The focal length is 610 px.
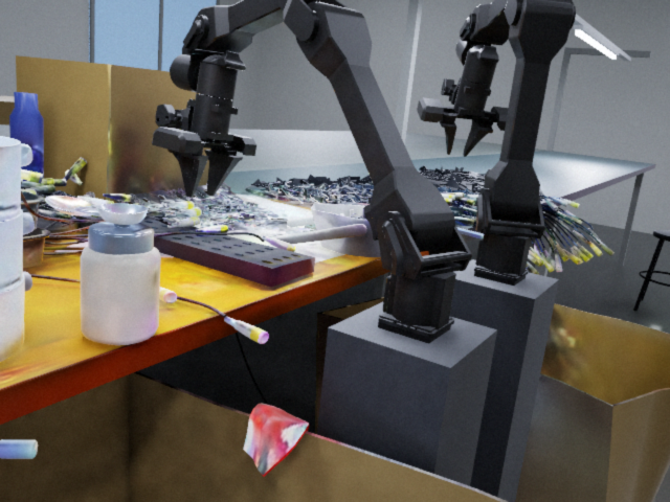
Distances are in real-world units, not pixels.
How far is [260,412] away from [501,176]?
0.488 metres

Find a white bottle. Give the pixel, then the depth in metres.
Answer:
[107,303], 0.535 metres

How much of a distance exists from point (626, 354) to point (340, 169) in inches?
41.02

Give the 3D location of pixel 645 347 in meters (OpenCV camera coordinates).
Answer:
(0.753, 0.235, 1.487)

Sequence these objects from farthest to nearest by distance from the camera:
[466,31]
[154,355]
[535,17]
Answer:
[466,31]
[535,17]
[154,355]

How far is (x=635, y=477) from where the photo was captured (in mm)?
1136

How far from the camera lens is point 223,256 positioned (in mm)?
790

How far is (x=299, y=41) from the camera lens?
72.6cm

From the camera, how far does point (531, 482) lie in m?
1.064

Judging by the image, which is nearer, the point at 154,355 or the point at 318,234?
the point at 154,355

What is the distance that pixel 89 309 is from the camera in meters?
0.541

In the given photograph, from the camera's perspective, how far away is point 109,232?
0.530 metres

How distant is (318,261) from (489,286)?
9.74 inches

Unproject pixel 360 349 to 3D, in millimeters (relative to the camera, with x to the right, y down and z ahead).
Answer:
(27, 102, 634)

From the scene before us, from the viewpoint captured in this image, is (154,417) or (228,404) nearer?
(154,417)

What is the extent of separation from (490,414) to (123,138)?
2.467 ft

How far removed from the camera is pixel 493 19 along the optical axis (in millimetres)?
1010

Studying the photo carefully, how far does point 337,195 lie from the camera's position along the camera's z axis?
1369mm

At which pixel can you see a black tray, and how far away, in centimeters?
[250, 267], 76.7 centimeters
